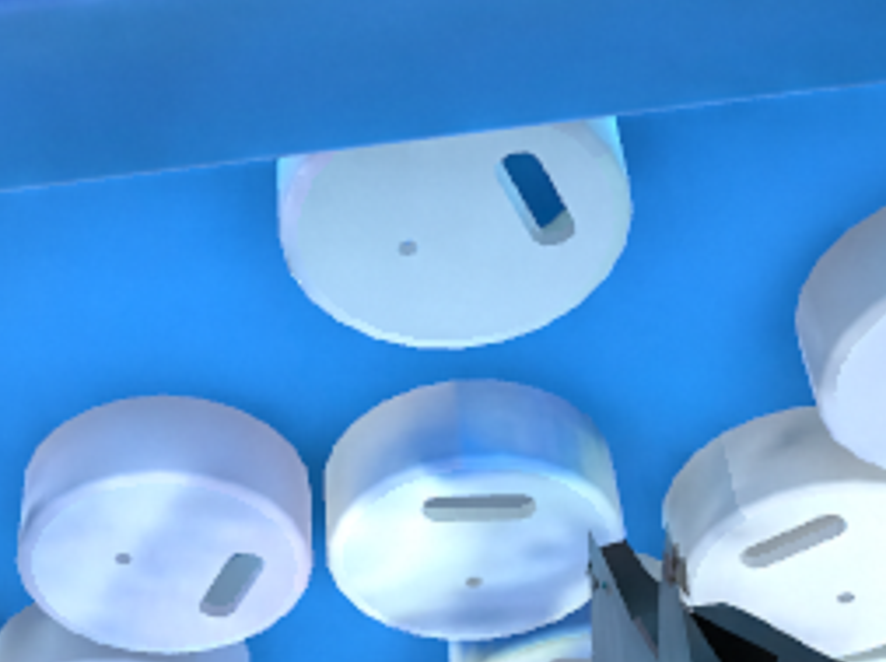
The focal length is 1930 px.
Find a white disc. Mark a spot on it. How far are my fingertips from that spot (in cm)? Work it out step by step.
Where the fingertips would meet: at (252, 462), depth ≈ 9.4 cm
White disc: at (474, 457), depth ≈ 14.1 cm
Ahead = object depth - fingertip depth = 14.1 - 9.4 = 4.7 cm
Right of the fingertips ≈ 1.6 cm
Down from the fingertips ≈ 0.5 cm
Total distance = sqrt(ahead^2 + right^2 + down^2) = sqrt(4.7^2 + 1.6^2 + 0.5^2) = 5.0 cm
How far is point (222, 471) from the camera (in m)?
0.144
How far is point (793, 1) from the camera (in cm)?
9.1
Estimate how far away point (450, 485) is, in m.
0.143
